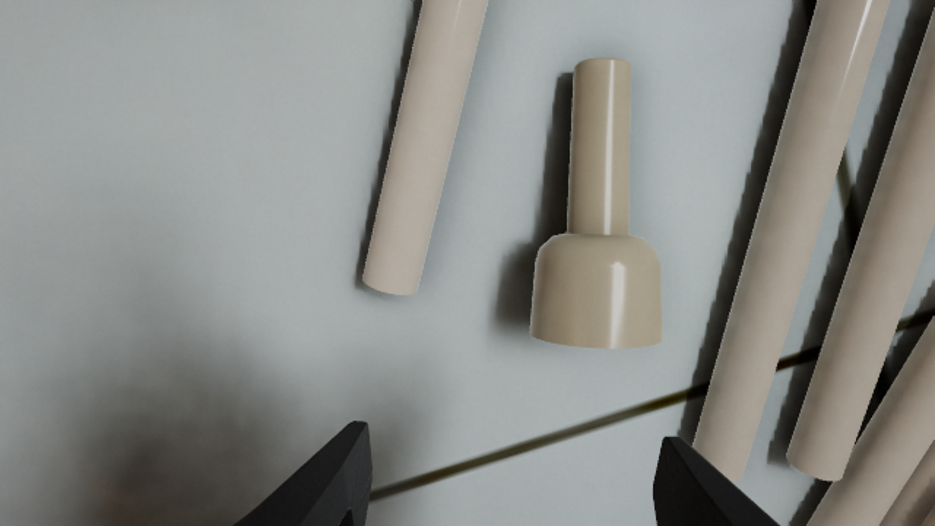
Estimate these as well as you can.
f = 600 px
**Do we move right or left to line up with the beige tube seen at (846, 43)?**
Right

**In the image from the wrist camera, what shift lines the gripper up on the surface at (796, 235) in millimetres?**
90 mm right / 1 mm up

**The gripper should point straight at the surface at (580, 237). How far must it move in each in-plane direction in millimetres?**
20 mm right / 5 mm up

**Looking at the image, is the surface at (893, 490) situated on the gripper's left or right?**
Right

**In the direction the gripper is pointing, how far off is the beige tube seen at (846, 43) in millimetres?**
Roughly 110 mm

**If the hand keeps moving straight where it points, how far until the fingertips are level with the surface at (893, 490) in millimetres?**
Roughly 81 mm

**What's the along-axis gap between the gripper tips and the surface at (580, 237) in millimetres?**
Roughly 81 mm

